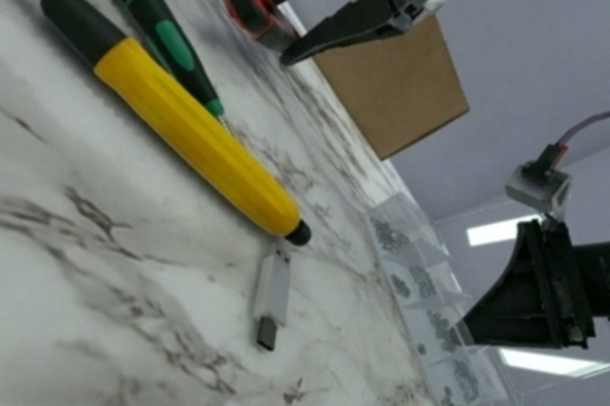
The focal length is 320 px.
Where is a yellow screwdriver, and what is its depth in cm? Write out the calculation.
Location: (178, 131)
Endpoints: (85, 60), (118, 26)
Span in the image = √((118 - 85)² + (60 - 26)²) = 47 px
Physical span ≈ 1.5 cm
Distance from the camera = focal length × physical span / span in the image = 320 × 1.5 / 47 = 10.2 cm
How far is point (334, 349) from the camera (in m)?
0.155
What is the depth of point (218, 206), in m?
0.129
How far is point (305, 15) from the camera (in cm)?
59.7
